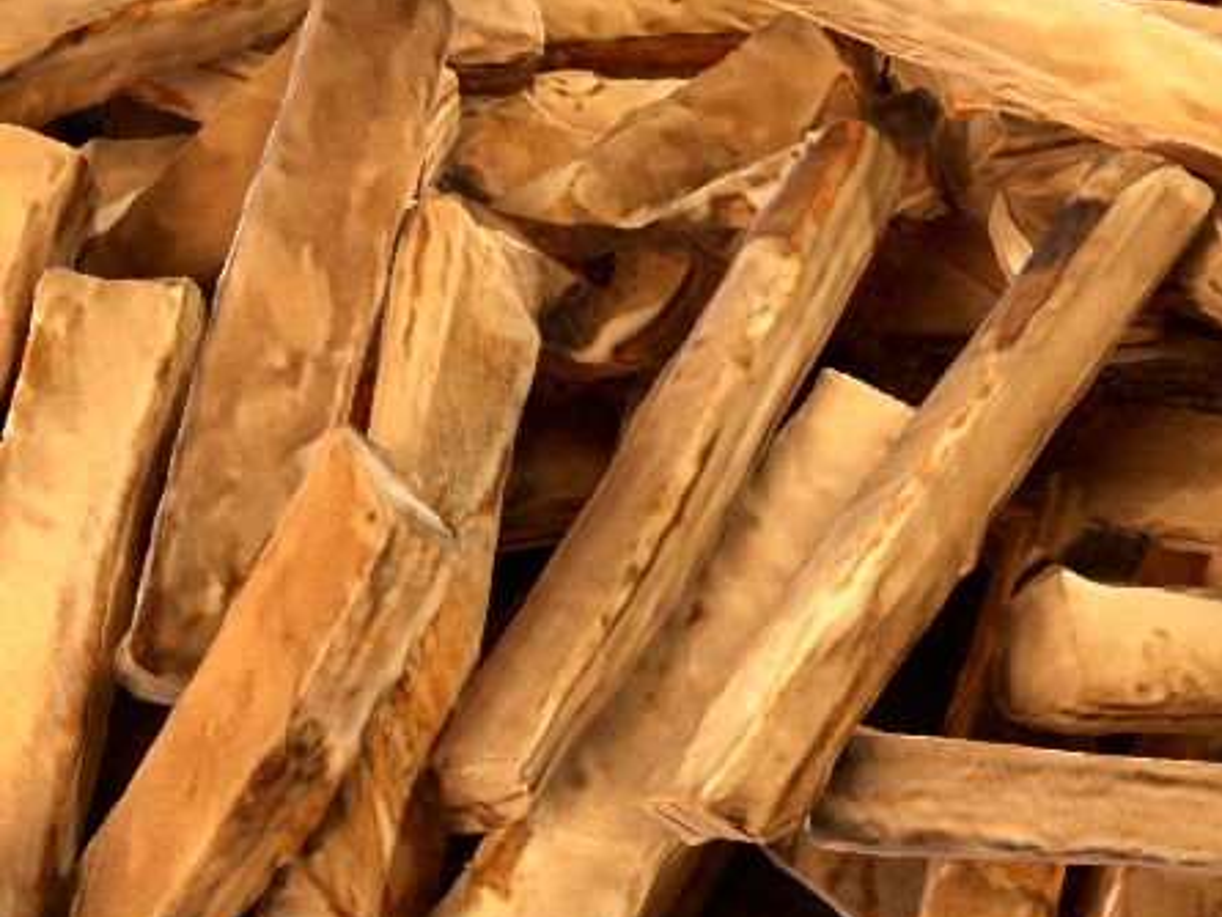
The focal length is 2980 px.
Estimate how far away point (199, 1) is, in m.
0.755
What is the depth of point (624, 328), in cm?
73.1
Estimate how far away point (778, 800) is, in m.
0.628
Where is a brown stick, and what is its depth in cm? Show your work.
Location: (1058, 814)
Endpoints: (1104, 864), (1114, 755)
Apparent size = sqrt((1114 - 1104)^2 + (864 - 755)^2) = 109 px
True size: about 2.4 cm
Depth = focal length * true size / apparent size = 2980 * 2.4 / 109 = 65.6 cm
